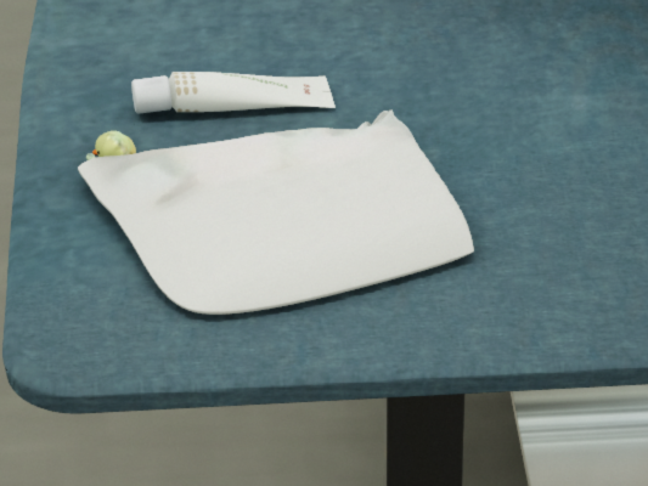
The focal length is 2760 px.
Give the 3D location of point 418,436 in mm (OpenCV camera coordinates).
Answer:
(86, 175, 2495)

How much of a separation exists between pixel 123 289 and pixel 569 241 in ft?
1.27

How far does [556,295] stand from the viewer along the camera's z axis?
232.8 cm

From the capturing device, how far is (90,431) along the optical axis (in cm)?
333.4

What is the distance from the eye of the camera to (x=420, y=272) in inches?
92.74

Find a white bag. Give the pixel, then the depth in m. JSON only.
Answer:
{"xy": [305, 202], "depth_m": 2.385}

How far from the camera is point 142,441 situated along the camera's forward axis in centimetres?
331.8

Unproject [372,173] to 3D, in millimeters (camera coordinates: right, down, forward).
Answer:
(43, -61, 2420)

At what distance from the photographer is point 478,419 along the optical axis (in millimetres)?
3345

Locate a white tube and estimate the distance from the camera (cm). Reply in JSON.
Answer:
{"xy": [209, 91], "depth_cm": 253.6}

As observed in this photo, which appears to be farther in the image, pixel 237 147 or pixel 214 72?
pixel 214 72

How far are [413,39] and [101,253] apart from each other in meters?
0.44

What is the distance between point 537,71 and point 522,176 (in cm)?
17.5

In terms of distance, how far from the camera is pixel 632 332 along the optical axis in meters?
2.29

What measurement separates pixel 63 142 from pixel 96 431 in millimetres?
877

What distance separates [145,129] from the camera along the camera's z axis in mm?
2534

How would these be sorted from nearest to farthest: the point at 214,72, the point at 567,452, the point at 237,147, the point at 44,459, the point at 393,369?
1. the point at 393,369
2. the point at 237,147
3. the point at 214,72
4. the point at 567,452
5. the point at 44,459

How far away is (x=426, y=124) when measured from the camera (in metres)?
2.54

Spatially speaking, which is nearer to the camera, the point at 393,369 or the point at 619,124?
the point at 393,369
